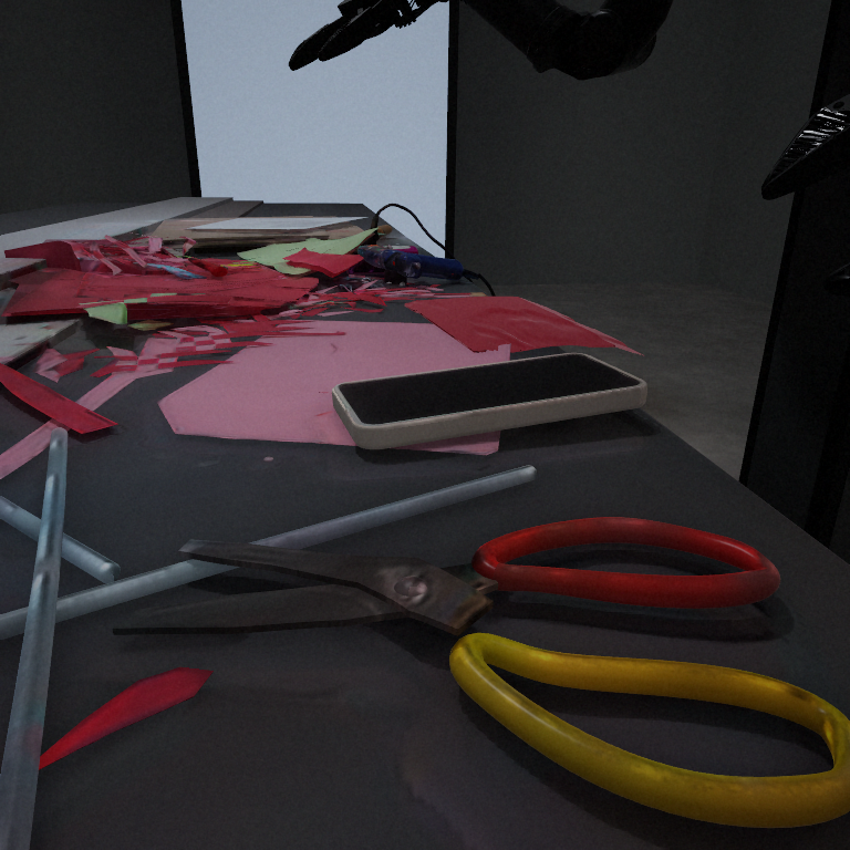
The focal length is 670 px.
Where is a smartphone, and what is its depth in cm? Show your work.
Position in the image: (417, 413)
Edges: (340, 418), (641, 378)
Span in the image = √((641 - 340)² + (418 - 378)²) = 304 px
Physical span ≈ 17.2 cm
Depth = focal length × physical span / span in the image = 670 × 17.2 / 304 = 37.9 cm
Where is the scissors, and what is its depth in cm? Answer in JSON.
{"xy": [339, 603], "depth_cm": 20.5}
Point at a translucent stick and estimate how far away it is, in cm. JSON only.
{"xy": [370, 517], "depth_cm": 26.5}
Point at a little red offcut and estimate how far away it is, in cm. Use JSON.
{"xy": [94, 726], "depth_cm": 16.6}
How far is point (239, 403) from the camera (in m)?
0.40
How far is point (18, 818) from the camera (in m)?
0.14
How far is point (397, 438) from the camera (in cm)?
33.2
